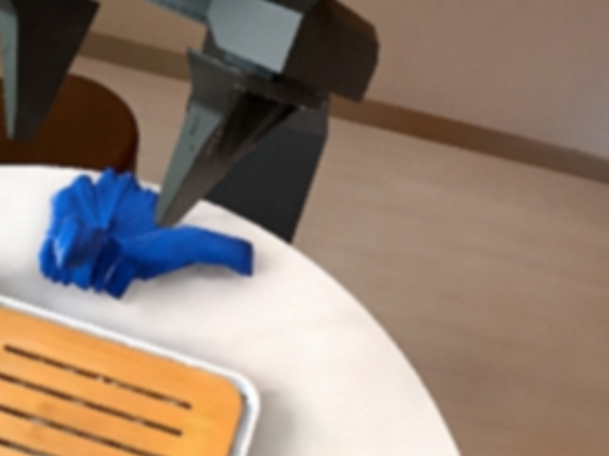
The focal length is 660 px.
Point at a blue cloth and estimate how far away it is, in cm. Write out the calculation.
Position in the image: (121, 220)
Endpoints: (49, 219), (252, 264)
Size in the image = sqrt((252 - 49)**2 + (264 - 219)**2) = 208 px
Actual size ~ 15.7 cm
Depth = focal length * actual size / size in the image = 660 * 15.7 / 208 = 49.8 cm
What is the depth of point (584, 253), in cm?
172.5
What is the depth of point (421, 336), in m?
1.46
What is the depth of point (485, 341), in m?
1.49
